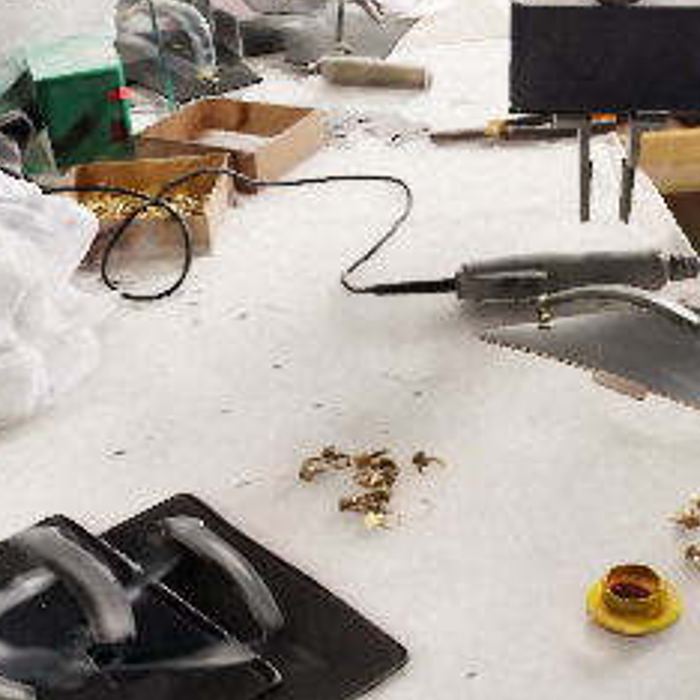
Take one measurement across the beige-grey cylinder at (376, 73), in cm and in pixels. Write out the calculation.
True size ≈ 14.8 cm
Edge pixels: (308, 70), (433, 77)
Size in pixels = √((433 - 308)² + (77 - 70)²) = 125 px
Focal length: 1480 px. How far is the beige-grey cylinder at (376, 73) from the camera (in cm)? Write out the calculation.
Distance = focal length × true size / size in pixels = 1480 × 14.8 / 125 = 175.2 cm
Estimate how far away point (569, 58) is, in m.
1.113
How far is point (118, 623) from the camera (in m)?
0.809
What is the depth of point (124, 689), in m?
0.802
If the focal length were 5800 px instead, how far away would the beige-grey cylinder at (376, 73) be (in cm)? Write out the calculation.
Distance = focal length × true size / size in pixels = 5800 × 14.8 / 125 = 686.7 cm
